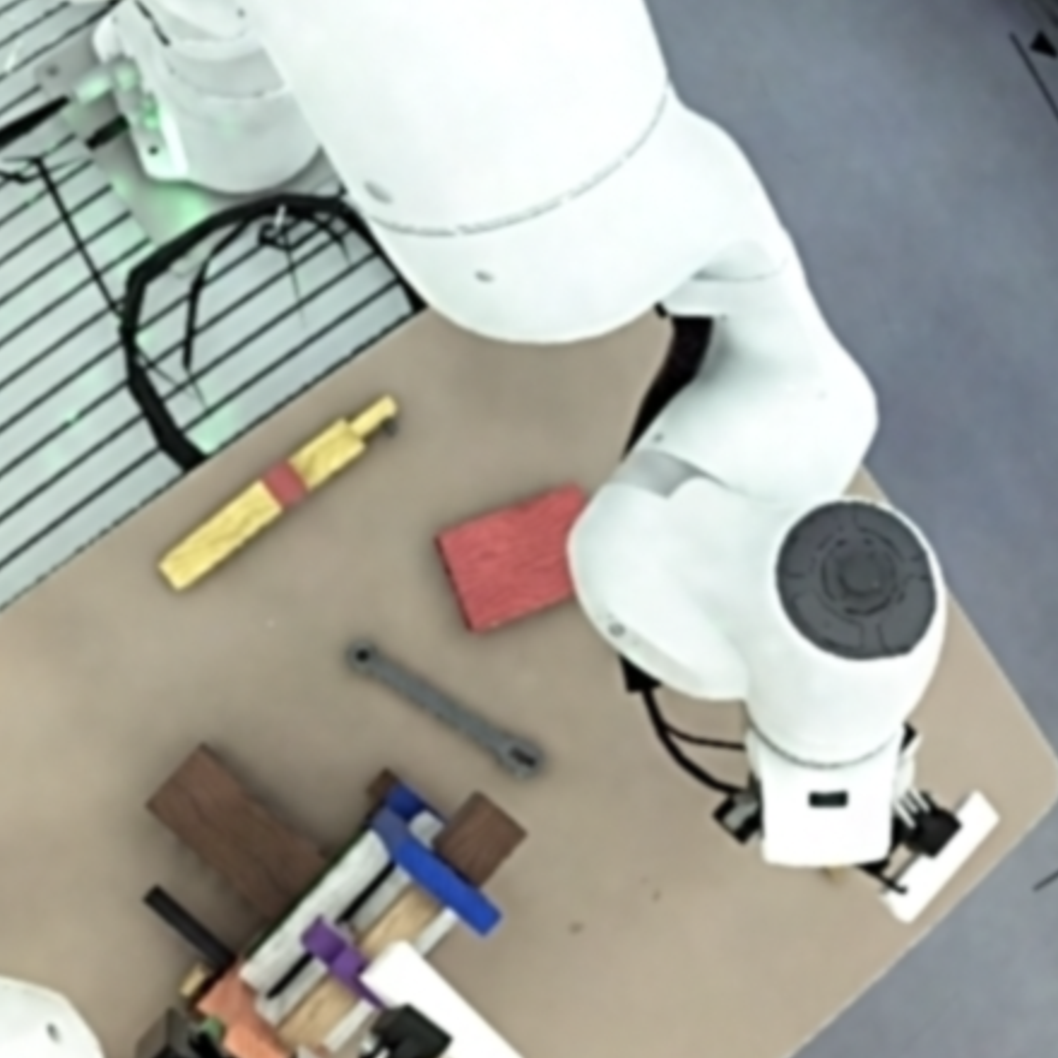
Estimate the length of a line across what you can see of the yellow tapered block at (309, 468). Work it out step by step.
Real size ≈ 19.0 cm
Endpoints: (166, 573), (396, 406)
Size in pixels = √((396 - 166)² + (573 - 406)²) = 284 px
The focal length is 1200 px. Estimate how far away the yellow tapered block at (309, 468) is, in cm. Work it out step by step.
Depth = focal length × real size / size in pixels = 1200 × 19.0 / 284 = 80.3 cm
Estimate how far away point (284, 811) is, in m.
0.777
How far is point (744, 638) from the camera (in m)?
0.493
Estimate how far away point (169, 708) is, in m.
0.776
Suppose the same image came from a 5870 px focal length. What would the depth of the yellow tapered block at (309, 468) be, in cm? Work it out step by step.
Depth = focal length × real size / size in pixels = 5870 × 19.0 / 284 = 392.7 cm
